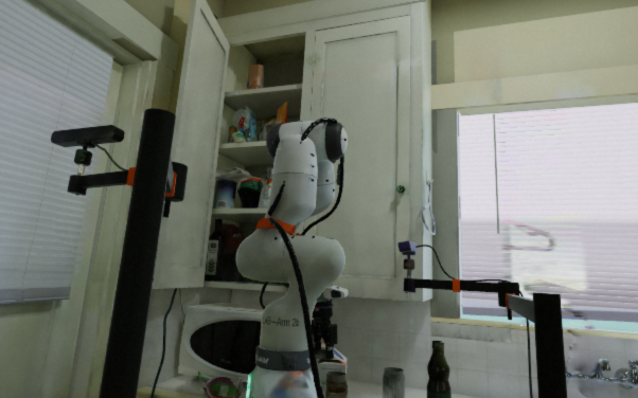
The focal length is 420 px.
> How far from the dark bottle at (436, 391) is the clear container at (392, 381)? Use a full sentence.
From the clear container at (392, 381) to the dark bottle at (436, 391) it is 0.5 ft.
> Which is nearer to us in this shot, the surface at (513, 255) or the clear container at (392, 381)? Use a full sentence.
Of the surface at (513, 255) and the clear container at (392, 381), the camera is closer to the clear container at (392, 381).
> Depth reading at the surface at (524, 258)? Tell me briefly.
The camera depth at the surface at (524, 258) is 5.3 ft.
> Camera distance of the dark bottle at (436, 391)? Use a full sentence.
The camera is separated from the dark bottle at (436, 391) by 3.8 ft.
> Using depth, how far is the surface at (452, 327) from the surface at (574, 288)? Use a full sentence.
The surface at (452, 327) and the surface at (574, 288) sit about 1.5 ft from each other.
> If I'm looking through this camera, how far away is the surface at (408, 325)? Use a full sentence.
Relative to the camera, the surface at (408, 325) sits at a depth of 5.5 ft.
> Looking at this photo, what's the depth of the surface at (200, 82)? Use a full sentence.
The distance from the camera to the surface at (200, 82) comes out to 5.2 ft.
